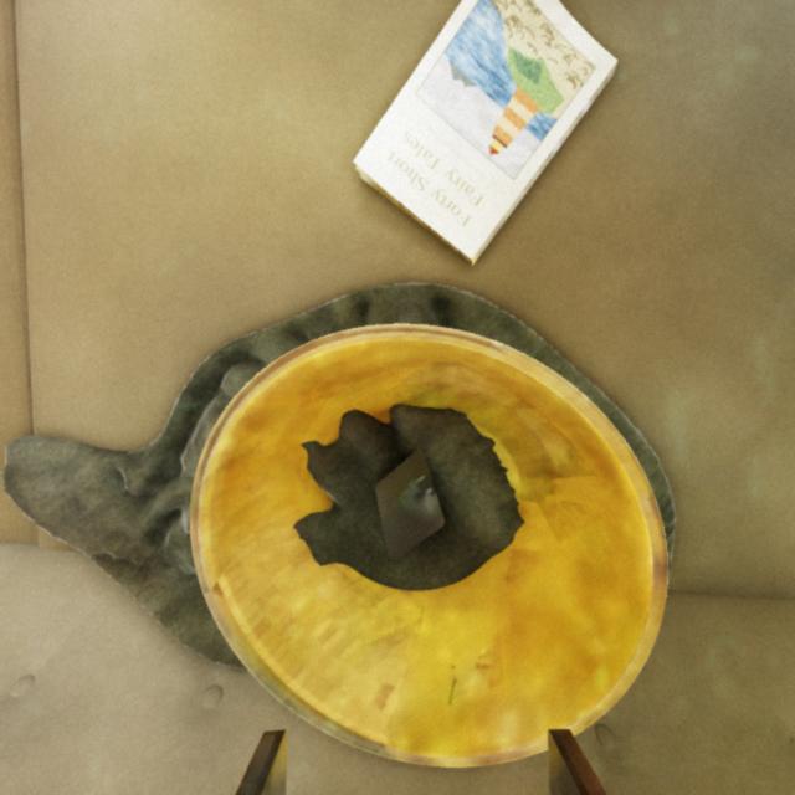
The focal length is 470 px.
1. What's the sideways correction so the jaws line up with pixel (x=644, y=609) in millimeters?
right by 128
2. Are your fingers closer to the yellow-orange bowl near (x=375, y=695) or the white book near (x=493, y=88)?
yellow-orange bowl
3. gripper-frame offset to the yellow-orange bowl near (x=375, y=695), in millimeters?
left by 22, down by 86, forward by 179
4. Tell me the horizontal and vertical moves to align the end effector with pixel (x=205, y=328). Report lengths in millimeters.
left by 181, up by 197
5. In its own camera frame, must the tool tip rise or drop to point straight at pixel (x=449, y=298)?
up
